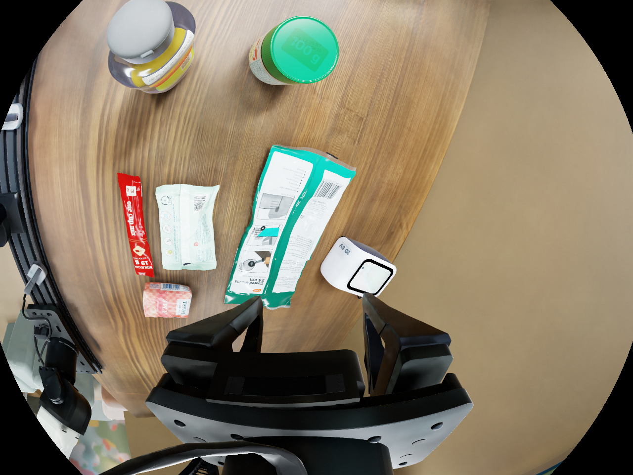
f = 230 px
d(the red coffee stick packet at (142, 261), the barcode scanner at (358, 276)):
38.8 centimetres.
the green white packet at (289, 198) observed depth:
31.6 centimetres.
greater camera distance (the pink tissue pack at (160, 294), the barcode scanner at (358, 276)):
The barcode scanner.
